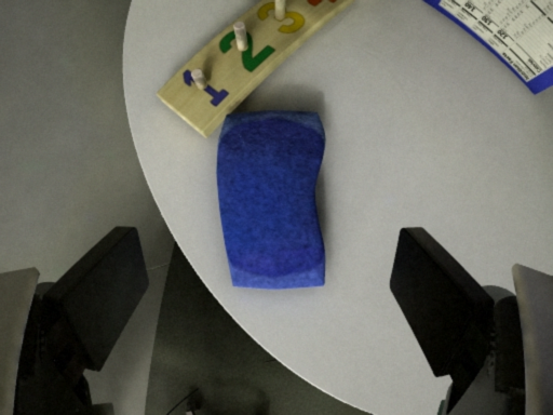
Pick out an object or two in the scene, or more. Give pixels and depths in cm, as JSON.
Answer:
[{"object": "wooden numbered peg board", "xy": [270, 42], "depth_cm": 17.6}]

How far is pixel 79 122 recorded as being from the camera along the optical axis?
45.5cm

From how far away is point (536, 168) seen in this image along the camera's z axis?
0.185 m

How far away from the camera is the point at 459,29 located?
196 mm

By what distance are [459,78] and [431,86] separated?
37 millimetres

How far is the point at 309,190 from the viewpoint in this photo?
6.30 inches

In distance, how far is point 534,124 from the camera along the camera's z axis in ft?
0.620

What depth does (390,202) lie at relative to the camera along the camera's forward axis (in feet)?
0.596

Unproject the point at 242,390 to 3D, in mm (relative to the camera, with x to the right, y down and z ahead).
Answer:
(-168, 902, 1183)

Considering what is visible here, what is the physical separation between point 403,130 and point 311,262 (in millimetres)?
117

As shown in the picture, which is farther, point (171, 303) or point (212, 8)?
point (171, 303)

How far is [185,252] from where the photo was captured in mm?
178

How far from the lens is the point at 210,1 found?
0.639ft

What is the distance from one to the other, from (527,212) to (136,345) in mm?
1279

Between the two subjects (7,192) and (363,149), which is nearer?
(363,149)

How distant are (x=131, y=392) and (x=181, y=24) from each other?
1.384 meters

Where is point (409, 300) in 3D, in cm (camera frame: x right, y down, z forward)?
(3.6, 2.5, 6.8)

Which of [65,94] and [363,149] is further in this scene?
[65,94]
